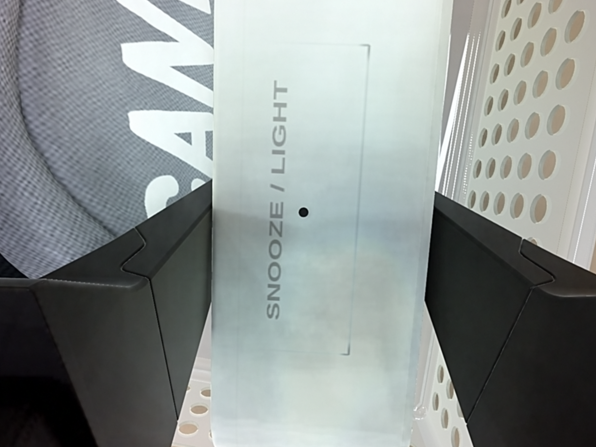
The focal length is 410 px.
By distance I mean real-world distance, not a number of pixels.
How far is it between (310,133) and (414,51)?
0.026m

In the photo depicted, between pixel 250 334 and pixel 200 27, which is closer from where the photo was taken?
pixel 250 334

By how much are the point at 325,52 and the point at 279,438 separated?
86 mm

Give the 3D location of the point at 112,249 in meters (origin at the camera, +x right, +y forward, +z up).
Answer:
(-0.031, 0.068, -0.004)

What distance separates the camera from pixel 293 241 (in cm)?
8.9

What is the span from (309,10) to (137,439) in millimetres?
81

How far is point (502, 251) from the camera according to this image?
74 mm

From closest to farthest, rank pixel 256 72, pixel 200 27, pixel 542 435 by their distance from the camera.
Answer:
pixel 542 435, pixel 256 72, pixel 200 27

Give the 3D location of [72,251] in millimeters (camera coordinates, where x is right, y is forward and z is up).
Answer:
(-59, 108, -7)

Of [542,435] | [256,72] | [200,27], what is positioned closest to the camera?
[542,435]

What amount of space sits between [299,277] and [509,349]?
0.137 feet

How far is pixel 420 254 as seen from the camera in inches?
3.47

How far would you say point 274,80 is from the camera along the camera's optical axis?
83 mm

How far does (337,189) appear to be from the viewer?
0.086 metres

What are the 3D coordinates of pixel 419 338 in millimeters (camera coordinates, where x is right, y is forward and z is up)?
(27, 92, -26)

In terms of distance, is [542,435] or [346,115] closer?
[542,435]

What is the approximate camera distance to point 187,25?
0.477 feet

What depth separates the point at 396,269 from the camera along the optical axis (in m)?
0.089

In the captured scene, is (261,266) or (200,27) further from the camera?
(200,27)

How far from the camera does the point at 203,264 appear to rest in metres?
0.087

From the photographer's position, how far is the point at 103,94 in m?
0.121

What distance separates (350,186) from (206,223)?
1.22 inches
